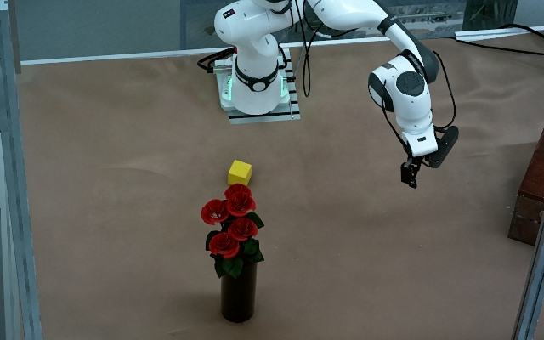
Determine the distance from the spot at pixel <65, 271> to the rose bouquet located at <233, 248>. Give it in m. 0.60 metres
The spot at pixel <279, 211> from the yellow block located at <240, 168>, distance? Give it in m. 0.16 metres
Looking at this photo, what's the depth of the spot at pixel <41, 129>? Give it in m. 5.08 metres
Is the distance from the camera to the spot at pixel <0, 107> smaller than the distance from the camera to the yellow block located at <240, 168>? yes
